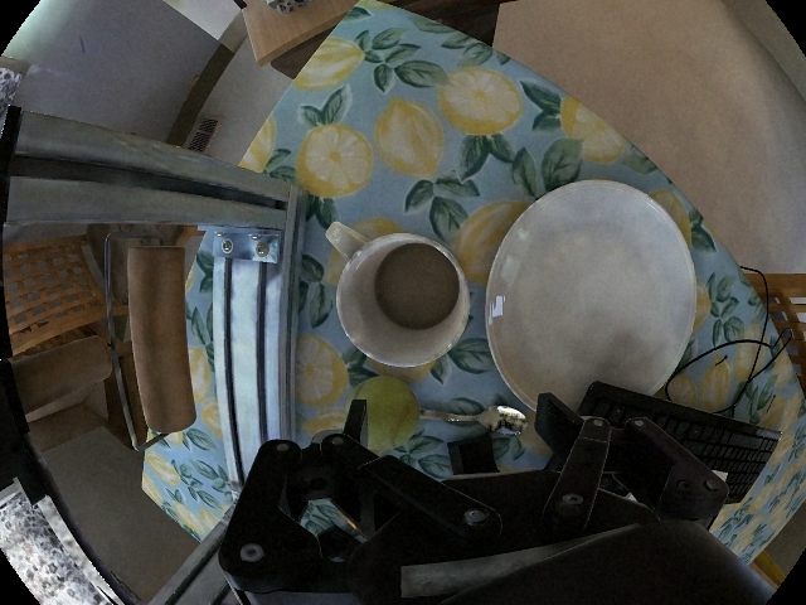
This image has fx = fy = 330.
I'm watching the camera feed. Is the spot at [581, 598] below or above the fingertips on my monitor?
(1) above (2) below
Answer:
(2)
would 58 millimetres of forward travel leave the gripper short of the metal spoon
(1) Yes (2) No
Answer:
(1)
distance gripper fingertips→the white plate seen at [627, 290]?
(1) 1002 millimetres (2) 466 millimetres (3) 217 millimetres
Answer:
(3)
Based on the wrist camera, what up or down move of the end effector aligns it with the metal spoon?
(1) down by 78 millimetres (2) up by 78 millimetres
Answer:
(1)
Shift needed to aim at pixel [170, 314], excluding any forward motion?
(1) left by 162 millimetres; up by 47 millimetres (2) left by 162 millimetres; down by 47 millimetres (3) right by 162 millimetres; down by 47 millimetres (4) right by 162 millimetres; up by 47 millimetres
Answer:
(1)
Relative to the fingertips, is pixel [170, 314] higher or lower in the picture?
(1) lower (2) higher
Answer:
(2)
